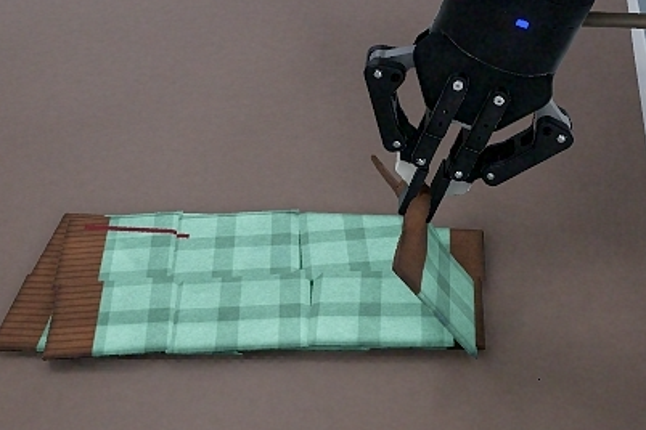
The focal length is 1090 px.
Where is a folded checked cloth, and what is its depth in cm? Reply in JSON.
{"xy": [283, 262], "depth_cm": 75.0}
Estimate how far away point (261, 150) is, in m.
0.89
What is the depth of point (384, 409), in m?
0.65
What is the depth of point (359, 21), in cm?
106.6
